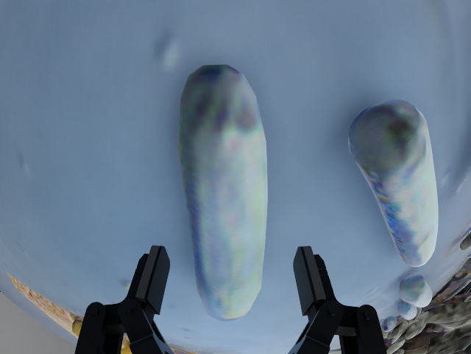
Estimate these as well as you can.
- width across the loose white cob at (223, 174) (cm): 3.9
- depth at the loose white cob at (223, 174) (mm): 81
